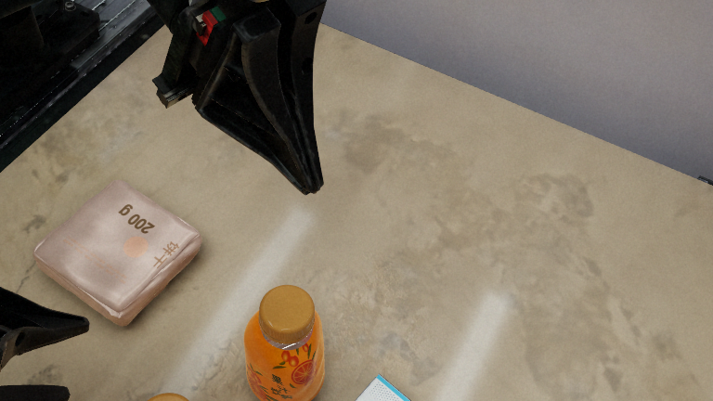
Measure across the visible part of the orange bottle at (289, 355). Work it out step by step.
Actual span: about 6.1 cm
Edge pixels: (245, 355), (324, 355)
Apparent span = 324 - 245 = 79 px
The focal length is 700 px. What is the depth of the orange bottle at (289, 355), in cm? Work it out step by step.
Depth = focal length * actual span / apparent span = 700 * 6.1 / 79 = 54.1 cm
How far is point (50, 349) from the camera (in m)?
0.593
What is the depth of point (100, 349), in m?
0.596
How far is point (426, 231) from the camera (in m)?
0.697
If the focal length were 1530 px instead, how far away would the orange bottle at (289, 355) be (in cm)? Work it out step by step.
Depth = focal length * actual span / apparent span = 1530 * 6.1 / 79 = 118.1 cm
